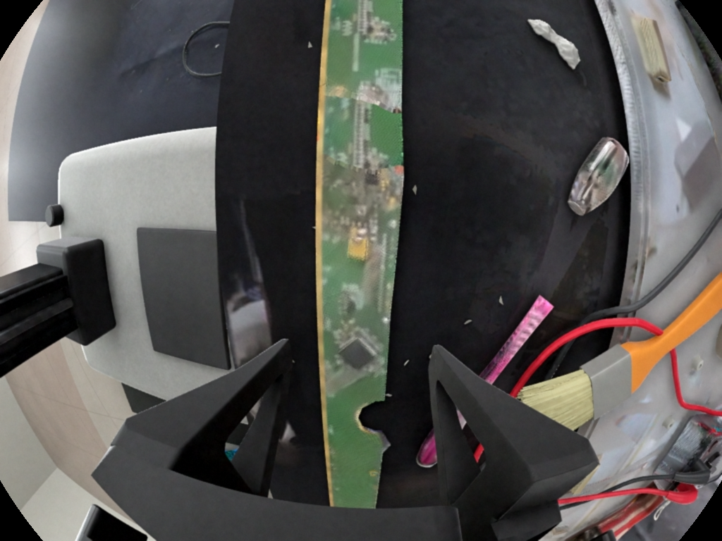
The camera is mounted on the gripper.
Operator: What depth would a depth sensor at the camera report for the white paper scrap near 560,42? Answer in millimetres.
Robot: 83 millimeters
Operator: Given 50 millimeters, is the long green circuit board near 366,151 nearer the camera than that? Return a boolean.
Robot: false
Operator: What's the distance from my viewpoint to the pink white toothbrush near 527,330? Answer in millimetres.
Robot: 111 millimeters
